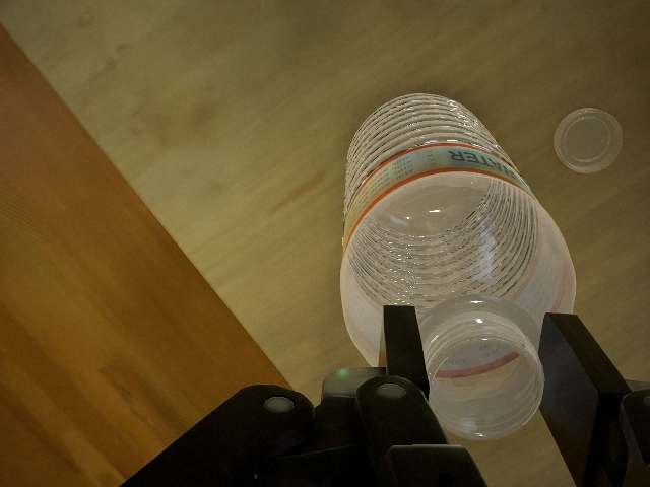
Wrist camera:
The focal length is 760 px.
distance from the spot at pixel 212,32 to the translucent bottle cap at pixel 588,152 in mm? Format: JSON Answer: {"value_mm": 181}
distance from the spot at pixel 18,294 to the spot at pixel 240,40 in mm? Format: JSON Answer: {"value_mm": 1157}
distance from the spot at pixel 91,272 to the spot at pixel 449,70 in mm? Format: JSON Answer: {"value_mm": 1114}
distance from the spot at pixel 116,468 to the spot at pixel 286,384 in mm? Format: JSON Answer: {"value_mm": 386}
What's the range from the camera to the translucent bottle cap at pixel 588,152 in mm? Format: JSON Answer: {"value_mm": 355}
